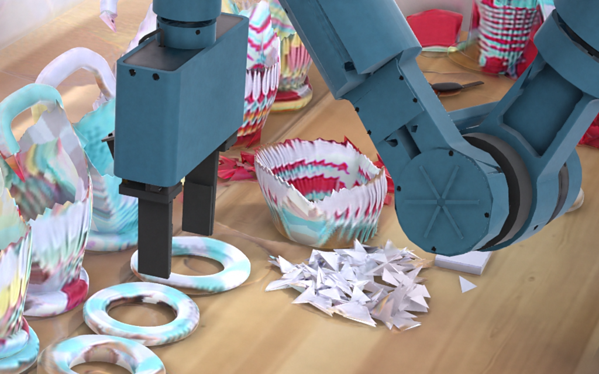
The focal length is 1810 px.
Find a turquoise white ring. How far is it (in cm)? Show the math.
Pixel: (96, 348)
Opposite edges: (39, 354), (155, 354)
Span in pixels = 155 − 39 = 116 px
True span ≈ 8.7 cm
Depth = focal length × true span ÷ span in pixels = 1810 × 8.7 ÷ 116 = 135.7 cm
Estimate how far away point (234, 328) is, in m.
1.446
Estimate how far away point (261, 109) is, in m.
1.791
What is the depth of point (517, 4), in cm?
209.6
